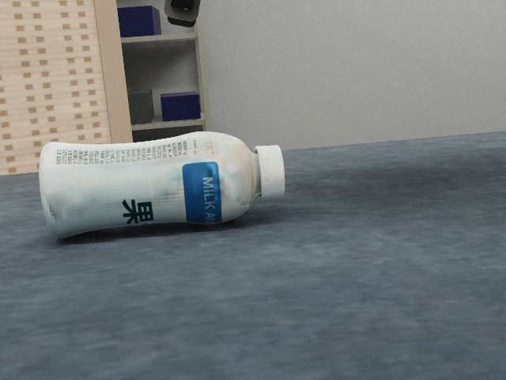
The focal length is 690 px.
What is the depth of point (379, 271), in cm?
37.8
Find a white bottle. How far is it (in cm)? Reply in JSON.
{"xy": [202, 186], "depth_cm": 47.3}
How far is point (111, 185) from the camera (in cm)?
47.0
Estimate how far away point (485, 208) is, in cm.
49.6
